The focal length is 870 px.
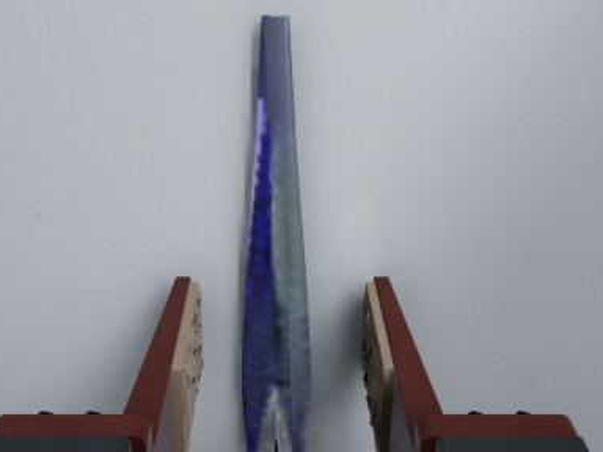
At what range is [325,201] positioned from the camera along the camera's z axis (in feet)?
0.675

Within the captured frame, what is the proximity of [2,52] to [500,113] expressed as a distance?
0.370 feet

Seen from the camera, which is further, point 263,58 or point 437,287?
point 437,287

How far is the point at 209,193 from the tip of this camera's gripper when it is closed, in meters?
0.036

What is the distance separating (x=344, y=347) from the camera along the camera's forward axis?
0.725 ft

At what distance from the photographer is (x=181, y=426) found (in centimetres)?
17.5

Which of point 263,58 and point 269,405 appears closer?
point 263,58

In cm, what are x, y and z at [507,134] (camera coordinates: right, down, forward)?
(4.7, -2.1, 20.0)

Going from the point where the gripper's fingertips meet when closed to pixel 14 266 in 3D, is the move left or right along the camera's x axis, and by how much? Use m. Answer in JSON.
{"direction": "left", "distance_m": 0.066}

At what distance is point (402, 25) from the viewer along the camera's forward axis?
0.190m

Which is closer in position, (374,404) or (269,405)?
(374,404)

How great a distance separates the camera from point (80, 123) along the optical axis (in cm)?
19.7

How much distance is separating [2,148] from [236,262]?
61mm

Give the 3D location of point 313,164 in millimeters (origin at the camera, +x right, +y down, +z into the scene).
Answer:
(3, -14, 202)

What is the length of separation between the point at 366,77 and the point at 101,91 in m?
0.060

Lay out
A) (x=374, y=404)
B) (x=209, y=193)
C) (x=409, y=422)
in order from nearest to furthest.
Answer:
(x=409, y=422) < (x=374, y=404) < (x=209, y=193)

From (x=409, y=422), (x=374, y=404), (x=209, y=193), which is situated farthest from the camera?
(x=209, y=193)

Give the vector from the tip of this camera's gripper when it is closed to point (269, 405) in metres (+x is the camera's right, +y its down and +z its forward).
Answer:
(-0.004, 0.023, 0.010)

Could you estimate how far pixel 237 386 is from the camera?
225 mm

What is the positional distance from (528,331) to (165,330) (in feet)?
0.309

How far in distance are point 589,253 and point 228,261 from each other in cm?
8.8

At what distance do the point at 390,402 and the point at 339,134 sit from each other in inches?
2.47

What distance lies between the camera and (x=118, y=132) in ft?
0.651

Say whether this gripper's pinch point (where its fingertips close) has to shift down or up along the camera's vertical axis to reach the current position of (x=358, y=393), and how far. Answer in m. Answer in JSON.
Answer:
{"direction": "down", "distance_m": 0.020}

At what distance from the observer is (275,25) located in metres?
0.185

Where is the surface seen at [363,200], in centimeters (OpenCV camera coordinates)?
(1.5, -0.6, 20.6)

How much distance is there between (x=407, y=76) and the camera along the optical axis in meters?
0.194
